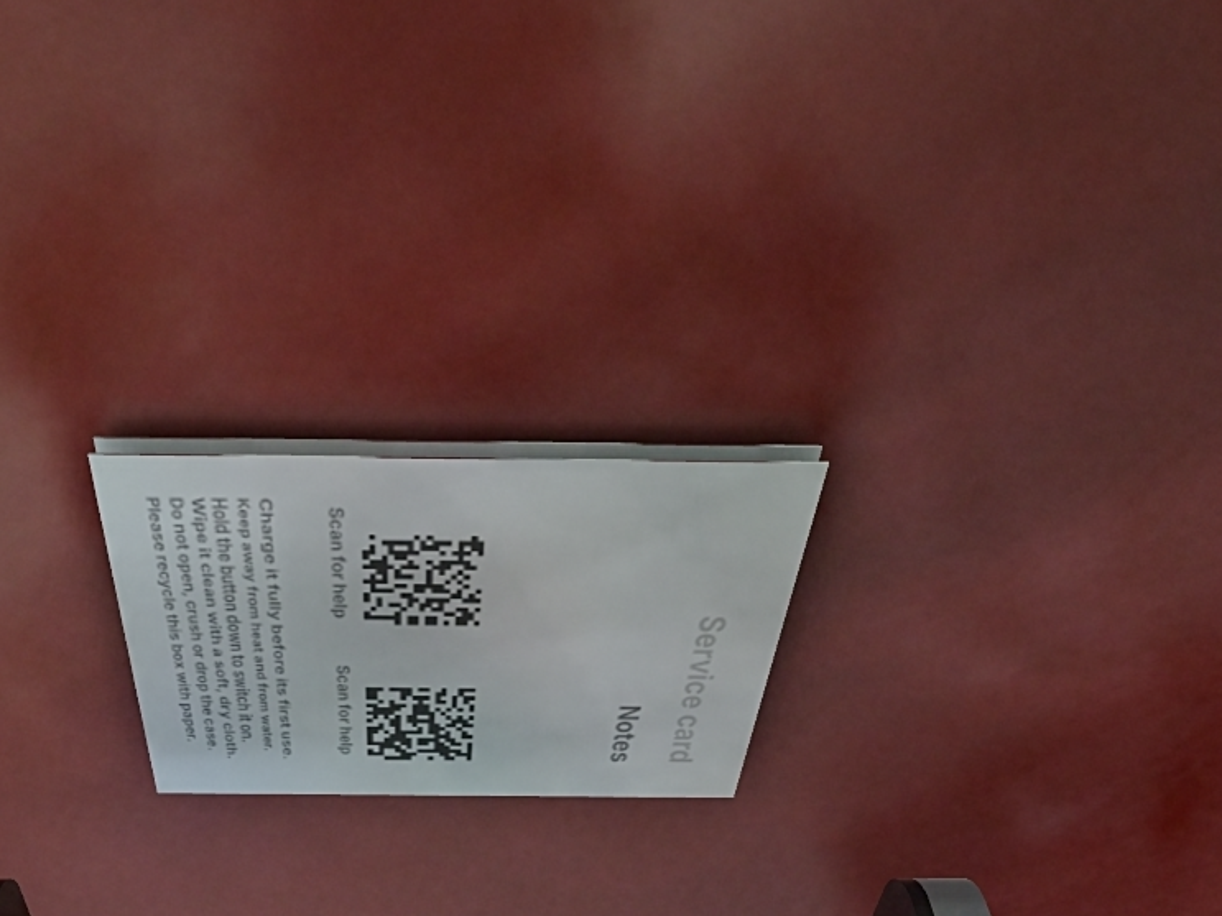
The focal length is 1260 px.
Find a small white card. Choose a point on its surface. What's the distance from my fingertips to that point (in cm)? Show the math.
Where the fingertips would meet: at (450, 886), depth ≈ 12.8 cm
Small white card: at (587, 688), depth ≈ 14.2 cm
Forward = object depth - fingertip depth = 14.2 - 12.8 = 1.4 cm
Right of the fingertips ≈ 1.6 cm
Down from the fingertips ≈ -1.9 cm
Distance = √(forward² + right² + down²) = √(1.4² + 1.6² + (-1.9)²) = 2.9 cm
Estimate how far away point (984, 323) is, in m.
0.116
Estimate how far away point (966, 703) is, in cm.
15.1
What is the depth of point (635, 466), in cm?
12.1
